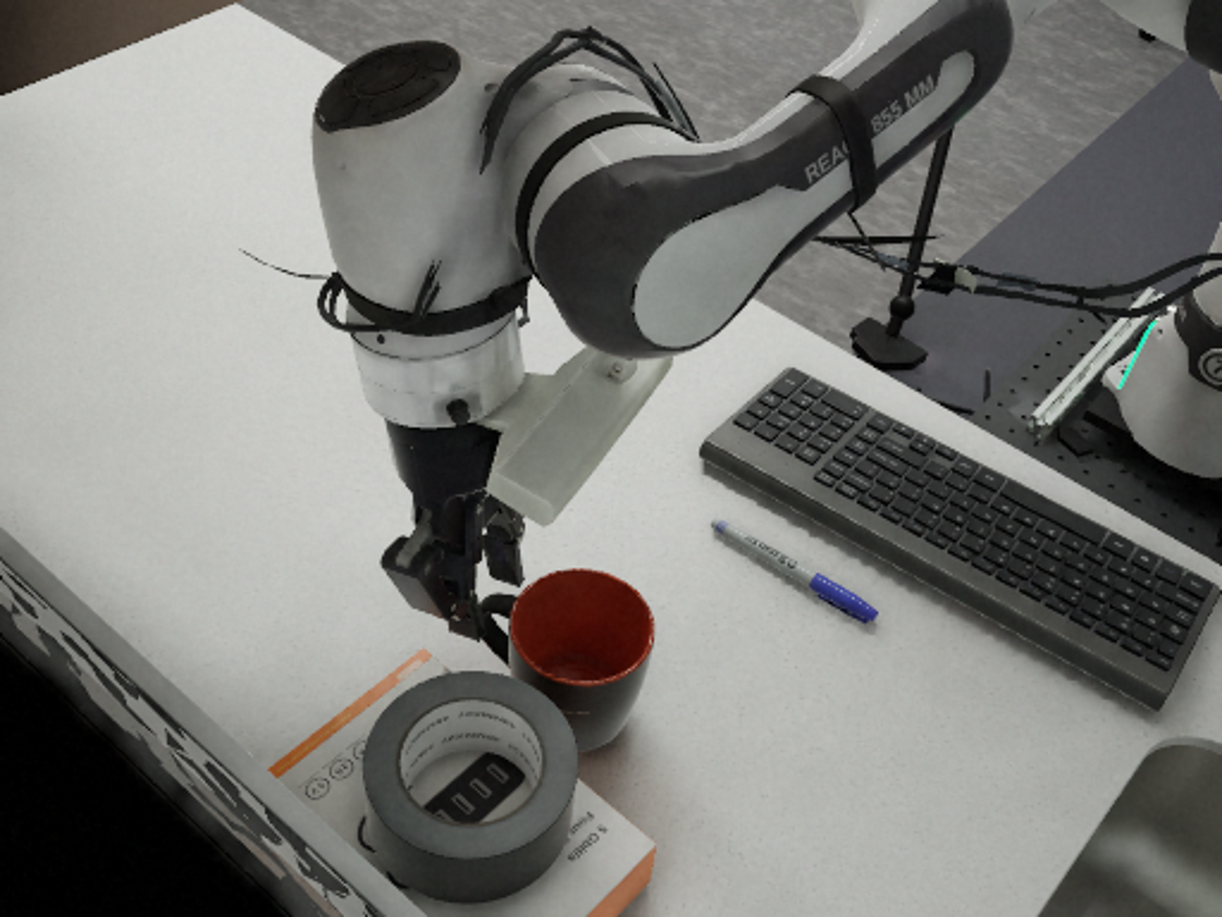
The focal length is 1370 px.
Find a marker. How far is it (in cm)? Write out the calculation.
Location: (779, 562)
Edges: (711, 522), (811, 578)
Apparent size = sqrt((811 - 711)^2 + (578 - 522)^2) = 115 px
Real size ≈ 8.4 cm
Depth = focal length * real size / apparent size = 1370 * 8.4 / 115 = 100.1 cm
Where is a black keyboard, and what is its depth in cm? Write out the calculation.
Location: (881, 464)
Edges: (745, 403), (1190, 650)
Apparent size = sqrt((1190 - 745)^2 + (650 - 403)^2) = 509 px
Real size ≈ 36.2 cm
Depth = focal length * real size / apparent size = 1370 * 36.2 / 509 = 97.4 cm
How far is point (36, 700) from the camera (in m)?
1.101
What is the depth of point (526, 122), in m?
0.649
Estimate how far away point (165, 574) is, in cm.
92.9
